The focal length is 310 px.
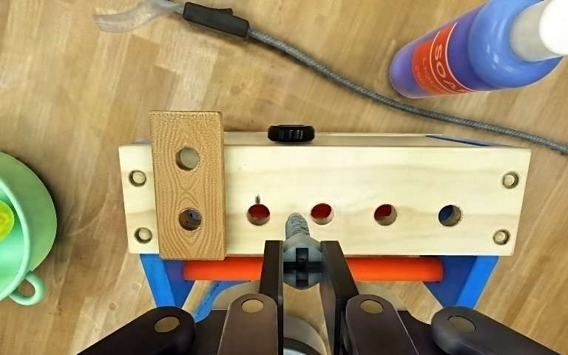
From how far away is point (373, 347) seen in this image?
0.202 ft

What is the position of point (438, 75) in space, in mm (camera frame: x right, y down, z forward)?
(103, -68, 208)

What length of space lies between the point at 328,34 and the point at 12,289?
0.37 meters

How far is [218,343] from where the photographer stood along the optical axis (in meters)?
0.07

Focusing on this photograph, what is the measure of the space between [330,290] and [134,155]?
5.83 inches

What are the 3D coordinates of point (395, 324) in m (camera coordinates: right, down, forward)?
(0.024, 0.032, 0.068)

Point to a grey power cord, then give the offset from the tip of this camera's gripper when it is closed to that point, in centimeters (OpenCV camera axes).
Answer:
(239,29), offset (-4.4, -16.0, 14.7)

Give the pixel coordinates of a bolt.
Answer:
(298,276)

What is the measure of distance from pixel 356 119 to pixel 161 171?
195 millimetres

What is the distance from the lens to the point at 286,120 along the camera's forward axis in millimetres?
302

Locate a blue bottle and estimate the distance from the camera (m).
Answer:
(430, 62), 0.211 m

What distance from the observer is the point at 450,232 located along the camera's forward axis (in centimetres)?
19.8

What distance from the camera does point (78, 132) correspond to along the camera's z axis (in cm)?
30.4

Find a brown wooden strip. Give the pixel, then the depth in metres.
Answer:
(208, 245), 0.188 metres

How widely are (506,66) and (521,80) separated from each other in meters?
0.01

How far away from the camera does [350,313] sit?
7.2cm

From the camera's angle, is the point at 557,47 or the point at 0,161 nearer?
the point at 557,47

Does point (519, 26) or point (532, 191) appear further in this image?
point (532, 191)

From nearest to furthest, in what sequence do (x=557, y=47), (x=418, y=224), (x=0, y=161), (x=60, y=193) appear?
(x=557, y=47) → (x=418, y=224) → (x=0, y=161) → (x=60, y=193)

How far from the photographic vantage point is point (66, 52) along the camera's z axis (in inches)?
11.36

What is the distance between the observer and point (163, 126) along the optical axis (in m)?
0.17
